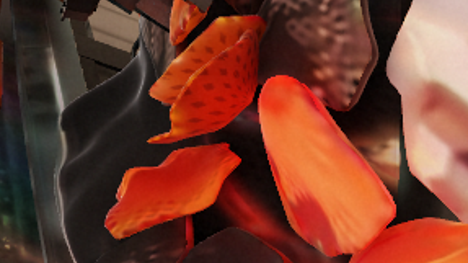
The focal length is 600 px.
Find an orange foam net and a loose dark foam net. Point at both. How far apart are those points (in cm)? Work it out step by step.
Orange foam net: pixel (199, 108), depth ≈ 37.9 cm
Loose dark foam net: pixel (310, 51), depth ≈ 38.2 cm
Difference across the image ≈ 7.9 cm
Depth difference = 38.2 - 37.9 = 0.3 cm
Distance = sqrt(difference across the image^2 + depth difference^2) = sqrt(7.9^2 + 0.3^2) = 7.9 cm
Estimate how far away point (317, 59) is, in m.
0.379
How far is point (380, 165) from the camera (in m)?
0.371
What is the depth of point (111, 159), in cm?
52.1
